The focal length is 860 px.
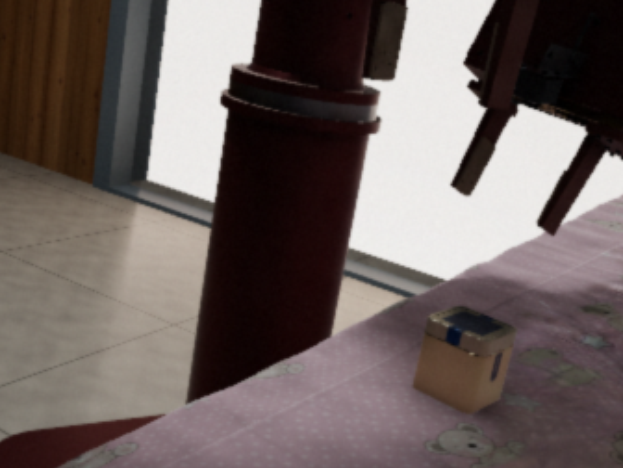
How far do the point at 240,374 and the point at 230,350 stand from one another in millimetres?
24

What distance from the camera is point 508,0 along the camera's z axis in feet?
1.320

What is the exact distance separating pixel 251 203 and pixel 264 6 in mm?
167

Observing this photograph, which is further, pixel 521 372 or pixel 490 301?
pixel 490 301

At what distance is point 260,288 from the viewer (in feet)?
2.494

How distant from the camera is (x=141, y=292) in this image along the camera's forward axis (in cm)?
221.6

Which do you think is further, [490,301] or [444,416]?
[490,301]

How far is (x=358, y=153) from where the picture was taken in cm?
75.9

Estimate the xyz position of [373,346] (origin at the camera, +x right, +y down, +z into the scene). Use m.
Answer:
(0.046, 0.084, 0.641)

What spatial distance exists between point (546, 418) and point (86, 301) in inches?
66.26

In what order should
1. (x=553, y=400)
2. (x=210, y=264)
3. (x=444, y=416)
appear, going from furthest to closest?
(x=210, y=264) > (x=553, y=400) > (x=444, y=416)

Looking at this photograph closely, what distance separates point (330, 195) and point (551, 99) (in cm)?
24.9

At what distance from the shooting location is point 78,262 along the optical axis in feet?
7.705

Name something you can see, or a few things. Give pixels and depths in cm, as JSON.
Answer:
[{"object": "square tin", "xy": [466, 383], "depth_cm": 55.0}]

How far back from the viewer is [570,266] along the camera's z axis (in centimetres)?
96.6

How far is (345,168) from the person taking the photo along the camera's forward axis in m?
0.750

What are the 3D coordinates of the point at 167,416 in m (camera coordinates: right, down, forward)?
(-0.081, 0.103, 0.486)

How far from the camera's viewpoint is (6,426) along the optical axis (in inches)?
59.07
